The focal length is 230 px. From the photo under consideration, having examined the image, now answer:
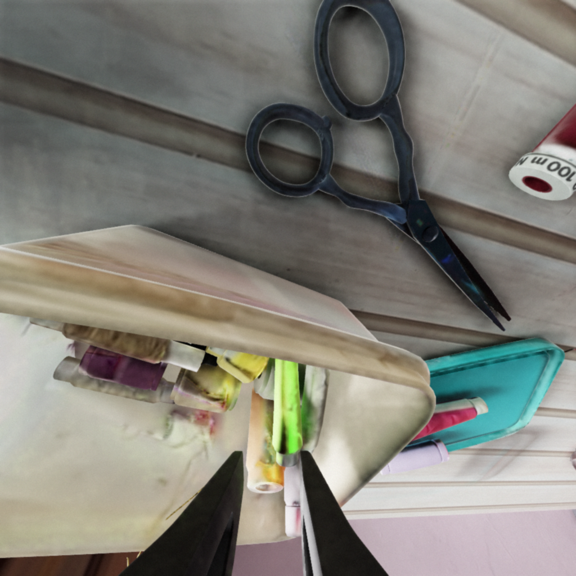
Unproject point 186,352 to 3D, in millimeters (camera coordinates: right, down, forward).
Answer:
(-39, 25, 88)

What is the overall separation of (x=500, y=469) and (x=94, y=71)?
1.269 feet

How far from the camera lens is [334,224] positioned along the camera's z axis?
92 millimetres

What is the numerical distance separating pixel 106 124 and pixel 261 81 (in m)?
0.048

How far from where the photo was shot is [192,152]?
76 mm

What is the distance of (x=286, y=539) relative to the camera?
0.095m

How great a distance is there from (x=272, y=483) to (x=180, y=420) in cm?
5.3

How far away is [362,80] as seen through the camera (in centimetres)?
7.2

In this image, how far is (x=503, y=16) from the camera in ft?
0.224

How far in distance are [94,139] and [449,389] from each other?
0.199 meters

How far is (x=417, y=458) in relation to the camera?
0.148 meters

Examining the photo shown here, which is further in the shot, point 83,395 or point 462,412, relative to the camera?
point 462,412

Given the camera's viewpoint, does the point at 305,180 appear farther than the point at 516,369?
No

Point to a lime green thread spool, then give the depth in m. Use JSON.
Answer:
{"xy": [287, 413], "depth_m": 0.086}

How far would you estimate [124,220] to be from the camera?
8.3 centimetres

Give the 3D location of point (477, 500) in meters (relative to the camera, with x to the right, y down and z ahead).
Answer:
(0.212, 0.238, 0.260)

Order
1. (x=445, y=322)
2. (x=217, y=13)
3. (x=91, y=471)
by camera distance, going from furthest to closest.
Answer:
(x=445, y=322) > (x=91, y=471) > (x=217, y=13)

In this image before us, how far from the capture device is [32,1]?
0.057 metres
